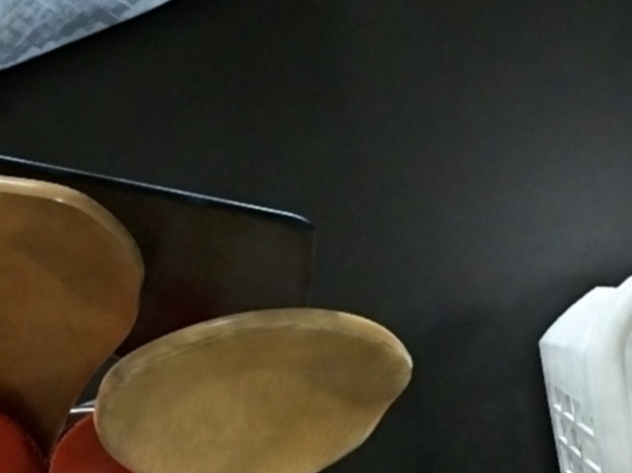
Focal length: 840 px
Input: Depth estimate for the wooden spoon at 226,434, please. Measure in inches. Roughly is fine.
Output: 7
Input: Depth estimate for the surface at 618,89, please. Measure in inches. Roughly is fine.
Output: 16
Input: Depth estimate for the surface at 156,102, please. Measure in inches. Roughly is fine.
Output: 16
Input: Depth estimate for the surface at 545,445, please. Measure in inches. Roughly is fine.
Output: 16
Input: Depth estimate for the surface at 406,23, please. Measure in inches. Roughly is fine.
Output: 16
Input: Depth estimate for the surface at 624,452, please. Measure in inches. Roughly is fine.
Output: 11
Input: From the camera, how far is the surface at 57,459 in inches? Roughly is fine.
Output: 7
